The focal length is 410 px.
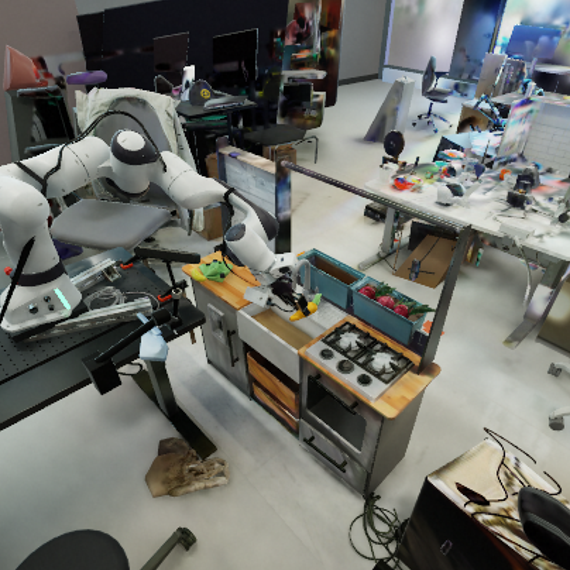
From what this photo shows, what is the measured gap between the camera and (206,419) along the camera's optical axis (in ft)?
6.020

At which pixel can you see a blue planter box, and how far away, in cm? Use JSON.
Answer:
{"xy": [328, 270], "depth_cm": 157.3}

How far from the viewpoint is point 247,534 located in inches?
56.07

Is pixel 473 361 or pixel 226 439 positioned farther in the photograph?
pixel 473 361

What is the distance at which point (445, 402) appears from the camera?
187.1cm

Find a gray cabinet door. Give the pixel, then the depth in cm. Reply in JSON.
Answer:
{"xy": [212, 306], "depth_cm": 176.0}

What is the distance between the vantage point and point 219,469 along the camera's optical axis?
160.8cm

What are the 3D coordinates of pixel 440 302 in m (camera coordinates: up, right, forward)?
(-0.050, 0.439, 1.119)

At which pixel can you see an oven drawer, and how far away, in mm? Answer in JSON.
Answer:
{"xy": [332, 459], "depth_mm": 1475}

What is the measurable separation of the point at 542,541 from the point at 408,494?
0.746 metres

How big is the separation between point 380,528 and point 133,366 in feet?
4.605

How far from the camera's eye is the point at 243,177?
5.346ft

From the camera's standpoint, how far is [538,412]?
1807 millimetres

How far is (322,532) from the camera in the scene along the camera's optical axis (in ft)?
4.647

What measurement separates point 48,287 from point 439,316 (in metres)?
1.119

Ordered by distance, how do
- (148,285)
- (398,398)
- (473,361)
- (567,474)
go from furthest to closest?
(473,361) > (567,474) > (148,285) > (398,398)

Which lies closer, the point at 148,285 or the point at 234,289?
the point at 148,285

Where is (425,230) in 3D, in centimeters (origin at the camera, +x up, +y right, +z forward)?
(38.4, 100.7, 289.1)

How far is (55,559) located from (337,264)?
120.6cm

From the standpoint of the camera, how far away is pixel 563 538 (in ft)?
2.689

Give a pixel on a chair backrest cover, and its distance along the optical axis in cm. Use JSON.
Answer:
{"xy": [162, 109], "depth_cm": 245.5}
